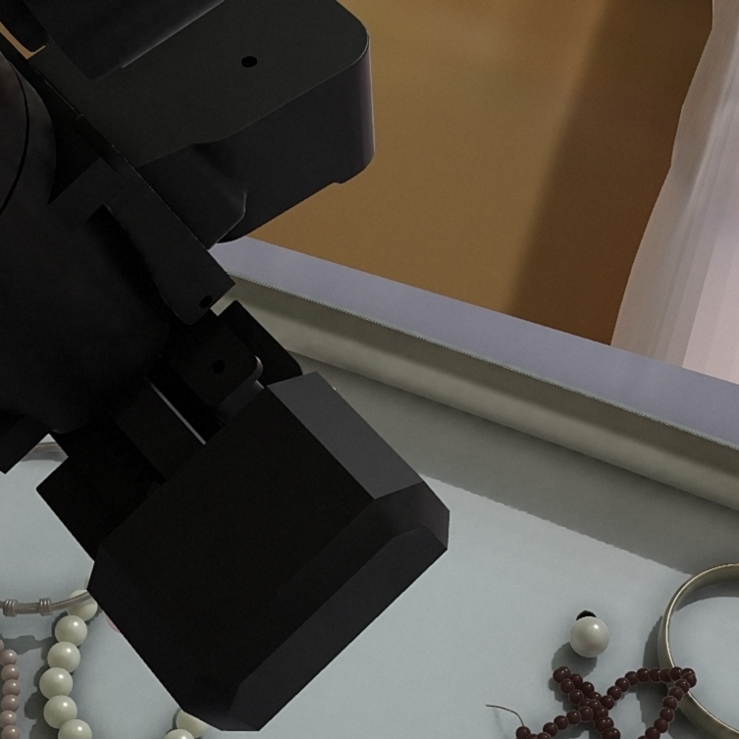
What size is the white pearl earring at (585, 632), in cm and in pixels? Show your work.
Actual size ≈ 1.3 cm
Endpoints: (572, 626), (608, 644)
Size in the image = sqrt((608 - 572)^2 + (644 - 626)^2) = 40 px
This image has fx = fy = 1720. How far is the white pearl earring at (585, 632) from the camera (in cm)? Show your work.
Distance = focal length * actual size / size in the image = 1720 * 1.3 / 40 = 55.9 cm
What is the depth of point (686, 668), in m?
0.536
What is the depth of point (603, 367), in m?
0.639
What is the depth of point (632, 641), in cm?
56.0
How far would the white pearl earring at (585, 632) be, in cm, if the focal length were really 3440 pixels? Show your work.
Distance = focal length * actual size / size in the image = 3440 * 1.3 / 40 = 111.8 cm
